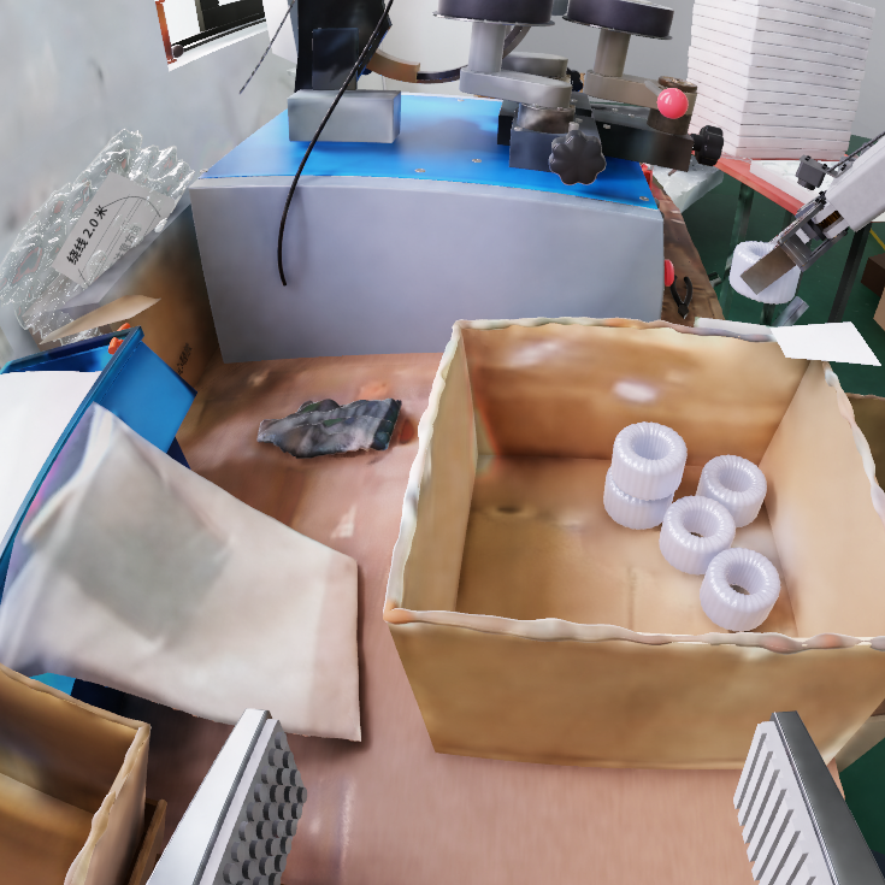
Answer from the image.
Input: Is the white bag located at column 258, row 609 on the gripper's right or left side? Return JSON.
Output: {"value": "left"}
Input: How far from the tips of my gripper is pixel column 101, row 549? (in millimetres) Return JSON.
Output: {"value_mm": 378}
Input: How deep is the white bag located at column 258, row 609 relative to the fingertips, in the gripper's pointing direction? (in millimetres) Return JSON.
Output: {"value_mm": 280}
